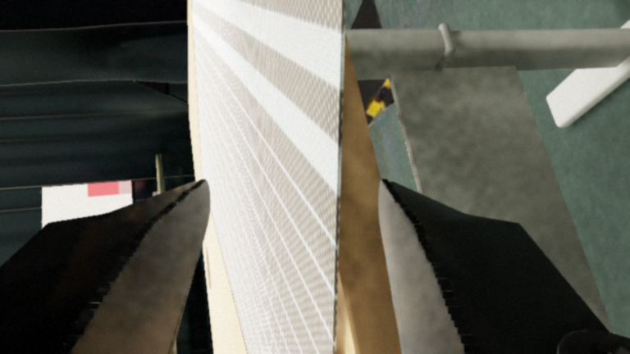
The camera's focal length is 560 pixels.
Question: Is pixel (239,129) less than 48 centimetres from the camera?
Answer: yes

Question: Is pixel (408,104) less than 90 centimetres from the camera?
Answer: yes

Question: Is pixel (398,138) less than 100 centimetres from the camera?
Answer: no

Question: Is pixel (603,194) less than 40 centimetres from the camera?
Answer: no

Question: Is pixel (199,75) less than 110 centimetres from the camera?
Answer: yes

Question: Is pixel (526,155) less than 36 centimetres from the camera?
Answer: no

